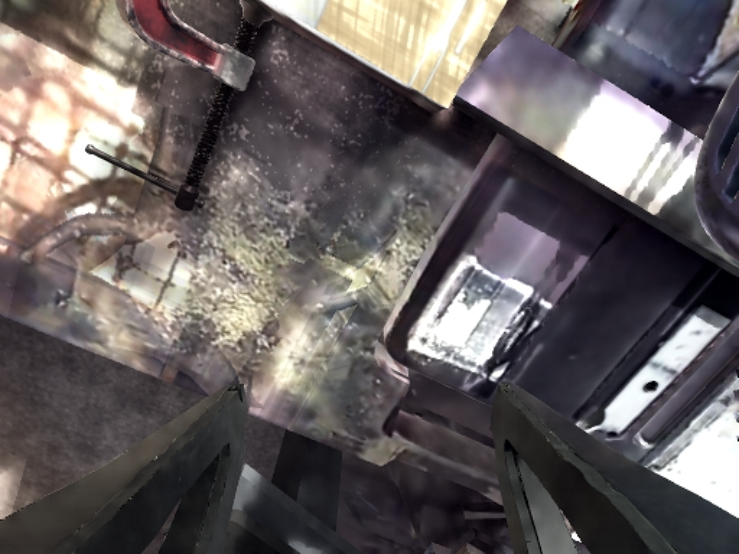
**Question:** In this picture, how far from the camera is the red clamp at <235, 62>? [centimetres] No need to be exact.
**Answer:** Roughly 20 cm

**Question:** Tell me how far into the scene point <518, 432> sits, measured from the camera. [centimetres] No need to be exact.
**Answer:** Roughly 8 cm

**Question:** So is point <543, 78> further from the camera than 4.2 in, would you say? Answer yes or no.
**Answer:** Yes

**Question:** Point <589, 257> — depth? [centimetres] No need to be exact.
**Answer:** Roughly 26 cm

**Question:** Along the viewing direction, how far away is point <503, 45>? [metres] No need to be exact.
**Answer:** Roughly 0.20 m

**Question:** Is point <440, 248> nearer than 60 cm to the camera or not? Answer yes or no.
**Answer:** Yes

